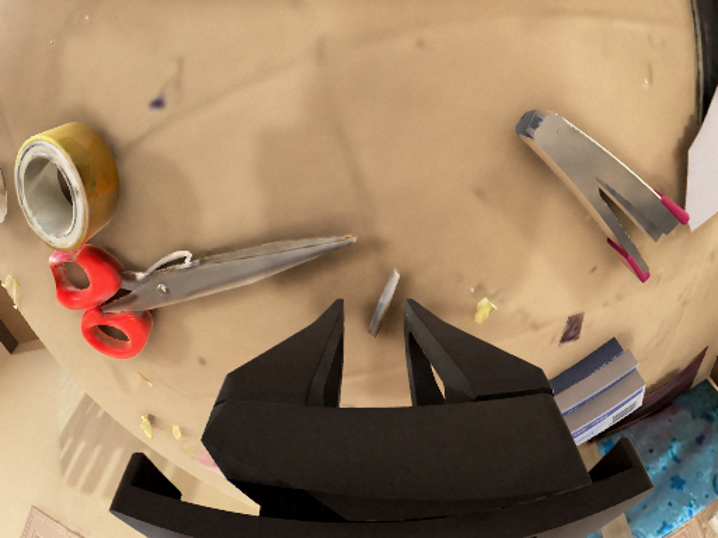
In the image from the wrist camera, what shift lines the gripper up on the spot at pixel [119, 418] (millimeters)?
left 221; down 141
How far is the spot at pixel [707, 290] displaced sideways from the gripper fingers (millimeters)?
right 253
What's the distance from the claw tips to the spot at pixel [373, 311] (millimeters)? Leave out the unit.
8
How far must I push the gripper forward so the fingertips line up with the spot at pixel [119, 418] (millimeters)? Leave out the unit.
14
Give me the range from the camera to the spot at pixel [707, 290]. Answer in millimeters. Leave out the unit.
145
